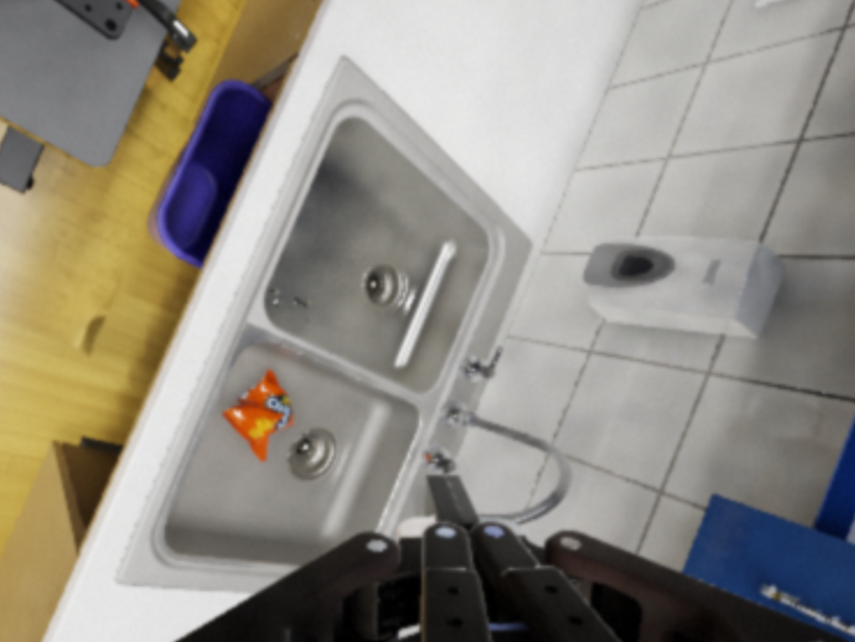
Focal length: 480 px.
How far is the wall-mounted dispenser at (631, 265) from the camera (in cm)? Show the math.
Real size ≈ 13.6 cm
Edges: (586, 265), (673, 265)
Apparent size = 673 - 586 = 87 px
Distance = focal length * real size / apparent size = 480 * 13.6 / 87 = 75.0 cm
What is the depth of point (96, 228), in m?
1.287
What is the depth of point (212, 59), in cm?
136.2
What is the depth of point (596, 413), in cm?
86.6
